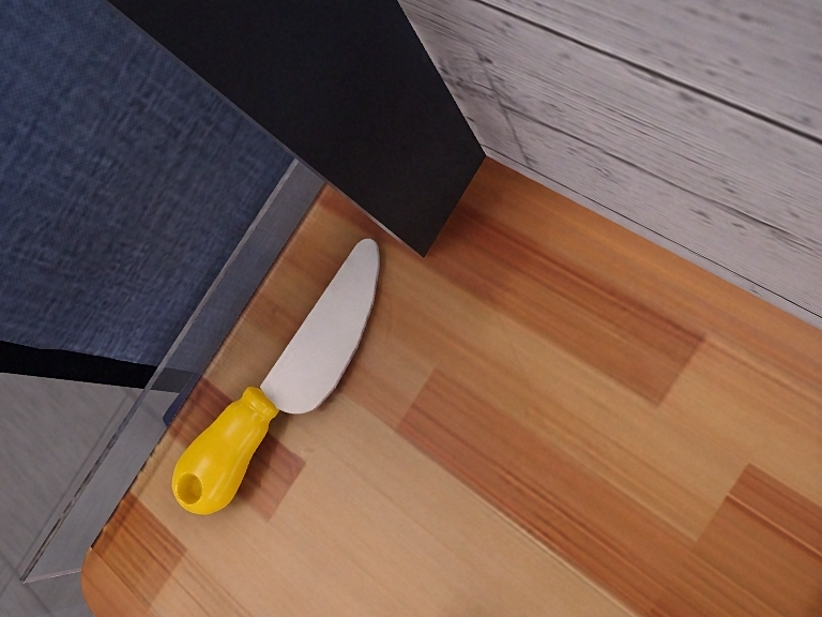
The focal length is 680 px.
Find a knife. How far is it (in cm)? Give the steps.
Position in the image: (222, 470)
Endpoints: (185, 509), (377, 278)
Size in the image = √((377 − 185)² + (509 − 278)²) = 300 px
Real size ≈ 11.8 cm
Depth = focal length × real size / size in the image = 680 × 11.8 / 300 = 26.7 cm
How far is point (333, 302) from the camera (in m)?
0.27
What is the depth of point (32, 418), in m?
1.00
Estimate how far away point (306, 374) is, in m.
0.27
